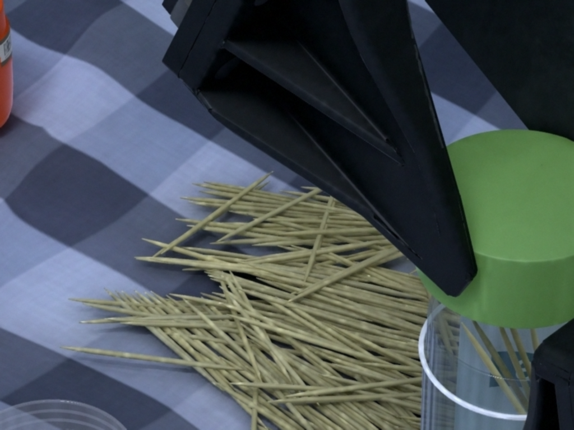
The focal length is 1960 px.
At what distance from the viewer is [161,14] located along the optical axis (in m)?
0.82

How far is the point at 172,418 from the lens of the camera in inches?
24.85

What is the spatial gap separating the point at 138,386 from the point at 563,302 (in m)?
0.22

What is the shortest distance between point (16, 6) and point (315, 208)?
188mm

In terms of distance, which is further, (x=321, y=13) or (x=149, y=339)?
(x=149, y=339)

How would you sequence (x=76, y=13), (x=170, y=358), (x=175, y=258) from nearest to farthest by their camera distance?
(x=170, y=358)
(x=175, y=258)
(x=76, y=13)

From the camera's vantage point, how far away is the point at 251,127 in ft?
1.51

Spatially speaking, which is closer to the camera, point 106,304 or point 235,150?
point 106,304

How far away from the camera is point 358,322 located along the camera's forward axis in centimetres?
67.0

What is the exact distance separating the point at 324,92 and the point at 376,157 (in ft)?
0.06

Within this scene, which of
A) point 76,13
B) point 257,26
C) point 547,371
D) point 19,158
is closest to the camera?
point 547,371

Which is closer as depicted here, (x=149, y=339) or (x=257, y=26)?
(x=257, y=26)

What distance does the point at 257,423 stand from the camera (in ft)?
2.09

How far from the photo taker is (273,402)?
0.64m

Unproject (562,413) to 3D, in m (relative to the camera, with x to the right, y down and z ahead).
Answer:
(0.058, 0.042, 0.416)

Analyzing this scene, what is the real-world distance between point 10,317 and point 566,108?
0.26m

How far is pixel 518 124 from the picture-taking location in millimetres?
761

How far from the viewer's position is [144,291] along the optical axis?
681mm

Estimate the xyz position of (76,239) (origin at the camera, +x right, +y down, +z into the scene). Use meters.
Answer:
(-0.076, 0.009, 0.708)

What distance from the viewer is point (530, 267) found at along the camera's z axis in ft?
1.48

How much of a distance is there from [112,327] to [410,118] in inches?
10.41

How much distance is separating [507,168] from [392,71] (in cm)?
6.2

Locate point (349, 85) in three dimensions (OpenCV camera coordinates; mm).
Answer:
(14, -29, 445)
